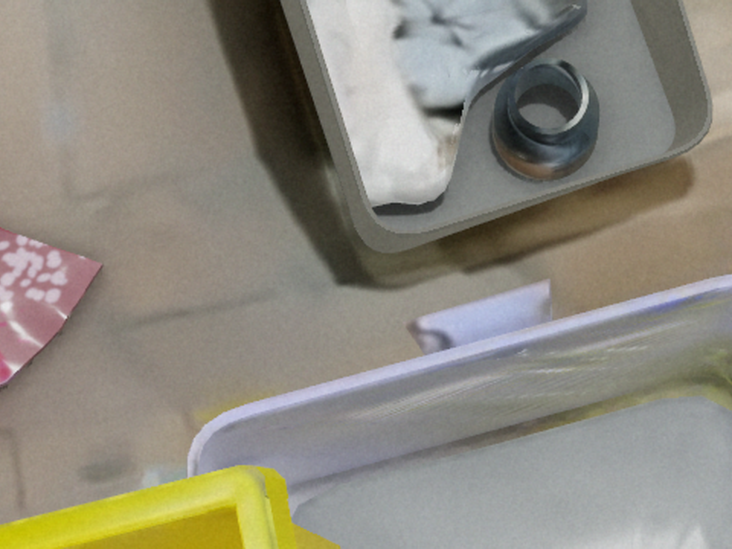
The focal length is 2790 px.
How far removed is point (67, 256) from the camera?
48.13 inches

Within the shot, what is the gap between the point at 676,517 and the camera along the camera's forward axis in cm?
110.6

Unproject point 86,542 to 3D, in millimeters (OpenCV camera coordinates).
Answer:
(-93, 89, 927)

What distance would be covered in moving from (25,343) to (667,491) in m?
0.294

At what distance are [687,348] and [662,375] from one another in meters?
0.040

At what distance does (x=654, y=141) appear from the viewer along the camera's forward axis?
4.056 feet

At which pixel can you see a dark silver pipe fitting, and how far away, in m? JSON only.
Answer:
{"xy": [526, 144], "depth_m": 1.202}

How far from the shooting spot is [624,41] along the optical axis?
1248 mm

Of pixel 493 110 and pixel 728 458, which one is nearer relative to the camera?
pixel 728 458

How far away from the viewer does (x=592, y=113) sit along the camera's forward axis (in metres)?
1.206

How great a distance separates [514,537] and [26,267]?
0.260 metres

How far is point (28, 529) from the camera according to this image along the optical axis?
935 millimetres

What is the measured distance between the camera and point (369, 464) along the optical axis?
1.193 metres

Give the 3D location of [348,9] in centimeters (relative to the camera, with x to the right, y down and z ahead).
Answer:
(-0.8, -11.5, 121.4)

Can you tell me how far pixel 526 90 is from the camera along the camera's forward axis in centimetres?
124.3

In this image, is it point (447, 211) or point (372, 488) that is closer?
point (372, 488)

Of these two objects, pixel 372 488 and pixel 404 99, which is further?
pixel 404 99

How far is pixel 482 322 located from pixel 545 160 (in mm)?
147
